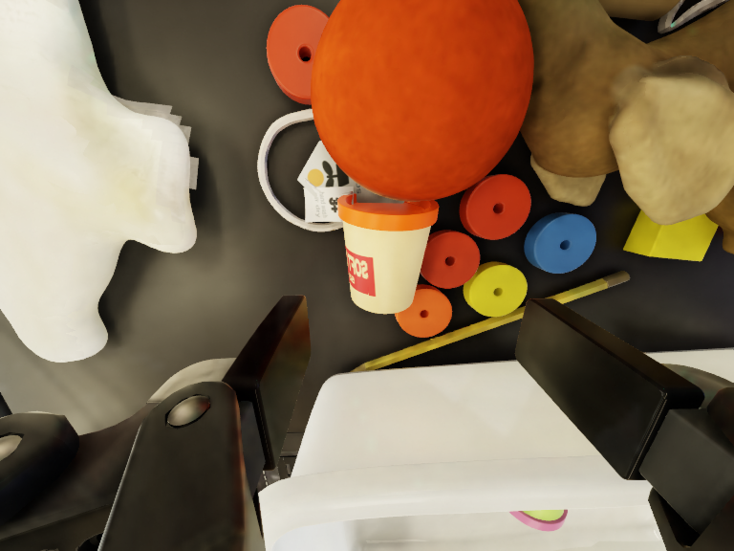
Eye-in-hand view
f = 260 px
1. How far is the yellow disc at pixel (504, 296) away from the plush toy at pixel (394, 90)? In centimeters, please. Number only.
13.6
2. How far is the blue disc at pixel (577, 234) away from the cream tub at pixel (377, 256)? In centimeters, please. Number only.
12.2
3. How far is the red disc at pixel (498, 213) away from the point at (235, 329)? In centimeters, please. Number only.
18.5
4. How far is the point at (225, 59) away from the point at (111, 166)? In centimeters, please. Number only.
7.4
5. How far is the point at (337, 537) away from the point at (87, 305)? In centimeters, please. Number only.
25.0
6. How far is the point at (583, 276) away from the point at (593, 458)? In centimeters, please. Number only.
11.5
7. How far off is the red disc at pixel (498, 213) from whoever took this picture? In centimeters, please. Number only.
14.8
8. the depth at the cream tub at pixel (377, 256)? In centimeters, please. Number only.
12.2
